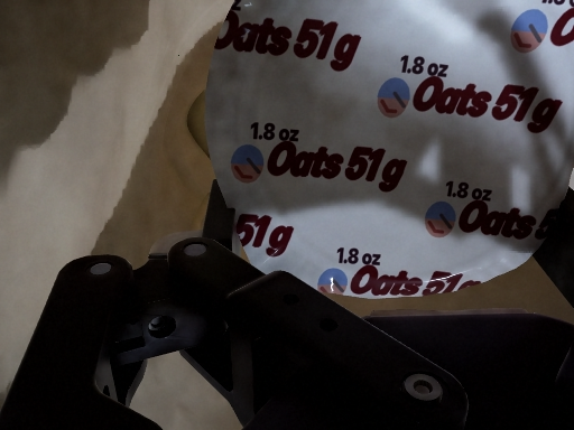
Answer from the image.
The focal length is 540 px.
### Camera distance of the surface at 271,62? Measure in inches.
The surface at 271,62 sits about 5.0 in away.

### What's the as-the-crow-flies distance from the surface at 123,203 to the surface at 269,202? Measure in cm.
That's roughly 12.4 cm.

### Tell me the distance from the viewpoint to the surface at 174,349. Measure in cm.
It's about 11.6 cm away.

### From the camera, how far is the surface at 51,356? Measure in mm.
Around 85 mm.

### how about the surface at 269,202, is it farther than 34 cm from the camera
no

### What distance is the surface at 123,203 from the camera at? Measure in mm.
About 240 mm.

